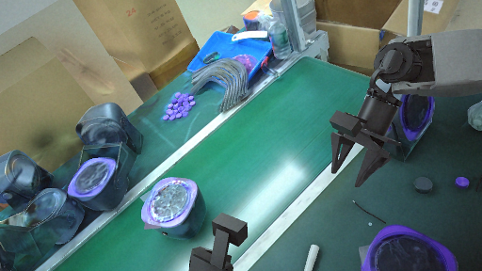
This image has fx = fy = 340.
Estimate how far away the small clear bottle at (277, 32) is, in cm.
122.9
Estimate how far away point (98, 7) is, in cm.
159.4
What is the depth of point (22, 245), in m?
0.928
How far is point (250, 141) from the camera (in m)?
1.092
